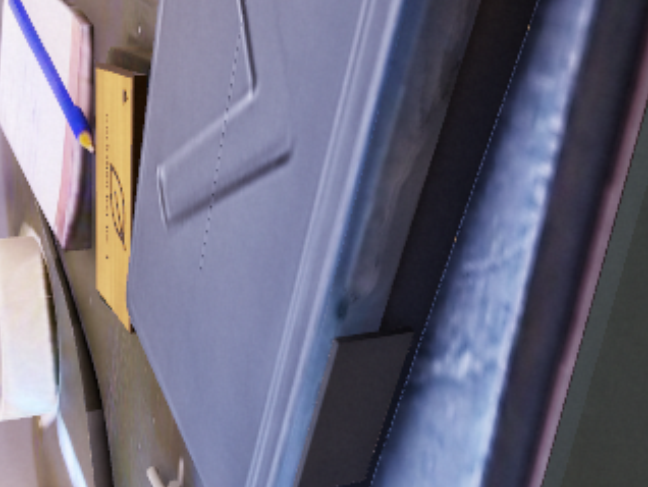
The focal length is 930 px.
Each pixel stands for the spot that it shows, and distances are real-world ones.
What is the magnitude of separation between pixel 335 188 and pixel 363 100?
15mm

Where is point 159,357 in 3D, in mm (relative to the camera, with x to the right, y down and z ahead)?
(-38, 26, 212)

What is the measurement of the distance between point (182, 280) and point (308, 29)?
7.6 cm

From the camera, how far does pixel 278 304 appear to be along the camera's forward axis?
0.500ft

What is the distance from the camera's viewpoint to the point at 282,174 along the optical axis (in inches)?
5.76

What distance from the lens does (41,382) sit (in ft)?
1.38

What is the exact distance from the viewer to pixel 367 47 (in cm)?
12.1

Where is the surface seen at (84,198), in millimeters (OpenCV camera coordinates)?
(-89, -17, 340)

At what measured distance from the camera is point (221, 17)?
16.2cm

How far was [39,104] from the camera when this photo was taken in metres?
0.37

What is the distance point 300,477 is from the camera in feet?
0.52

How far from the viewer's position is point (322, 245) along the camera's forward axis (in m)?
0.14
